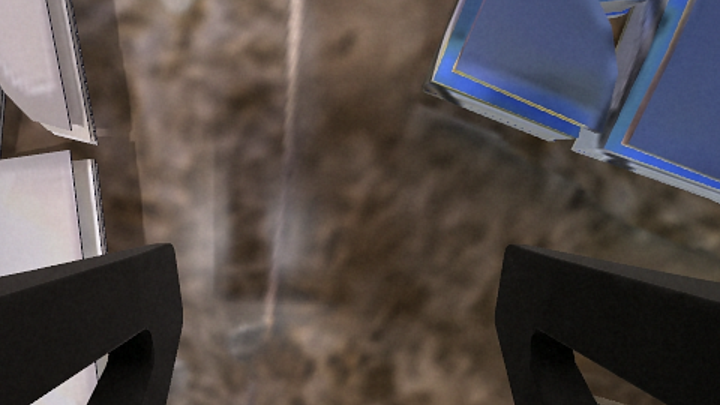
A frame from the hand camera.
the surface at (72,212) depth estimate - 5.5 inches.
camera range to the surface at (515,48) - 6.1 inches.
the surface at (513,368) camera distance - 3.1 inches.
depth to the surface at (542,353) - 2.9 inches.
